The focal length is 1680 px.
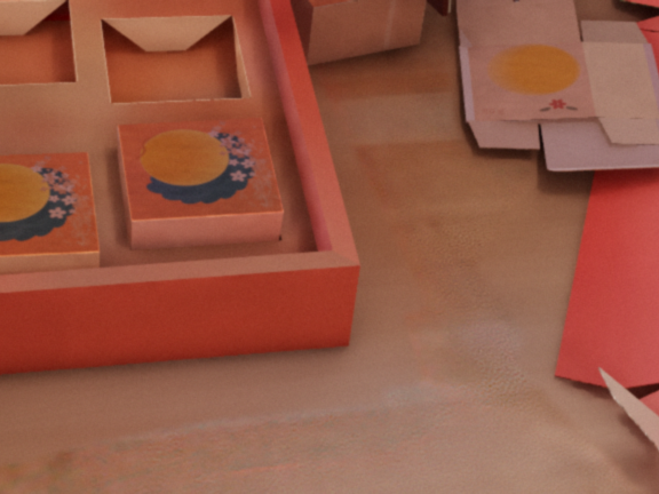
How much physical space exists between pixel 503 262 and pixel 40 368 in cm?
28.0

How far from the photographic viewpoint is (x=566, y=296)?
0.976m

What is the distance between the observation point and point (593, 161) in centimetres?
104.3

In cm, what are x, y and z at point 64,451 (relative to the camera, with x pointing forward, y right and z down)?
(86.2, -13.6, 10.5)

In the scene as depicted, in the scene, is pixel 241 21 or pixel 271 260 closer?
pixel 271 260

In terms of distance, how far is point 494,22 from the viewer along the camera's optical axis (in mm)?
1153

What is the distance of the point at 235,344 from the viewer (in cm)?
91.3

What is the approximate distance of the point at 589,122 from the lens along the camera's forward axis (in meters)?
1.072

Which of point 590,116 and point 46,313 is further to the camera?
point 590,116

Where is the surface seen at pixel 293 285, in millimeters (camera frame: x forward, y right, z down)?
(889, -19, 20)

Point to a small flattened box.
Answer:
[525,58]

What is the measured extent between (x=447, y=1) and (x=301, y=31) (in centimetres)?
10.2

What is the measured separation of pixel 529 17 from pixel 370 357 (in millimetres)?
336

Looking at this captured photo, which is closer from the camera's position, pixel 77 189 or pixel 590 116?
pixel 77 189

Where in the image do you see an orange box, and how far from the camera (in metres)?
(161, 173), 0.941 metres

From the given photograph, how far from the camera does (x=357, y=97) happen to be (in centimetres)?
109.2

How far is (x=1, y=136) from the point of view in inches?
38.71

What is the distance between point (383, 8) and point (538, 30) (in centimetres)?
11.5

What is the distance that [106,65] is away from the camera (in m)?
1.087
